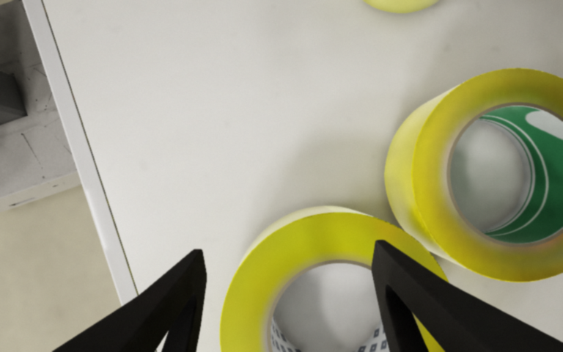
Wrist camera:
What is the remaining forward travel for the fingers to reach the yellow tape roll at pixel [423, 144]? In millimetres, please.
Roughly 78 mm ahead of the tips.
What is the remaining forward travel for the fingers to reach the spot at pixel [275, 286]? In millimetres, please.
Roughly 40 mm ahead of the tips.
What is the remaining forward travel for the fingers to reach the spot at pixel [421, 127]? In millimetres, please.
Roughly 84 mm ahead of the tips.
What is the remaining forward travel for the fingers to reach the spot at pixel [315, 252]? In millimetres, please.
Roughly 49 mm ahead of the tips.
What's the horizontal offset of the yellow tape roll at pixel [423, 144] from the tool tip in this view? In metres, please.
Around 0.077 m to the right.
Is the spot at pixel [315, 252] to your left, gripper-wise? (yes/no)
no
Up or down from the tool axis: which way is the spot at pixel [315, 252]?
Go down.
